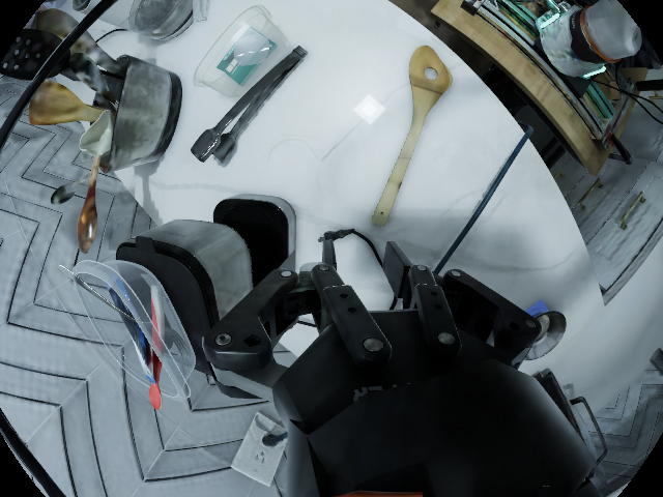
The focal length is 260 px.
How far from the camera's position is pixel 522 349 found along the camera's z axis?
8.3cm

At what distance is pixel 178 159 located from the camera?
0.440 meters

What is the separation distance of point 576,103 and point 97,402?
1075mm

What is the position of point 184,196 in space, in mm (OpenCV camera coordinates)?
(-298, -106, 467)

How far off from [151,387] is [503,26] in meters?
0.891

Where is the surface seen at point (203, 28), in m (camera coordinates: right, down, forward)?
(-0.244, -0.420, 0.330)

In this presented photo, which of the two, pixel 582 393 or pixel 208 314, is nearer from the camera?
pixel 208 314

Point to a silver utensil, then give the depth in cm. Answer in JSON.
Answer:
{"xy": [269, 81], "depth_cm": 33.2}

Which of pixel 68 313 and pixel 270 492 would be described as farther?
pixel 270 492

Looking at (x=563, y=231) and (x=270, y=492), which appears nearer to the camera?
(x=270, y=492)

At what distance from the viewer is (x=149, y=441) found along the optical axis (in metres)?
0.231

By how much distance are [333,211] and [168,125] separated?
0.356 meters

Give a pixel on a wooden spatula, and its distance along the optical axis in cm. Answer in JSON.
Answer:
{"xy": [423, 93], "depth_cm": 31.9}

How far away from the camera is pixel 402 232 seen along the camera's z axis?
0.413 m

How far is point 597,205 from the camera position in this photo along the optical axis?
1.827ft

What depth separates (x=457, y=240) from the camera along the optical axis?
34.9 cm

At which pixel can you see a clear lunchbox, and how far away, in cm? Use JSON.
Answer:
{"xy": [156, 303], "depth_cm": 19.0}

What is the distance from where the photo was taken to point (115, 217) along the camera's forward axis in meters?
0.425

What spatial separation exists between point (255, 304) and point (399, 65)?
0.392m

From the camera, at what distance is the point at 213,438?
0.305 meters

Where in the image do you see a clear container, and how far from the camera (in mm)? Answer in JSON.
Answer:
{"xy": [244, 45], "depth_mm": 259}
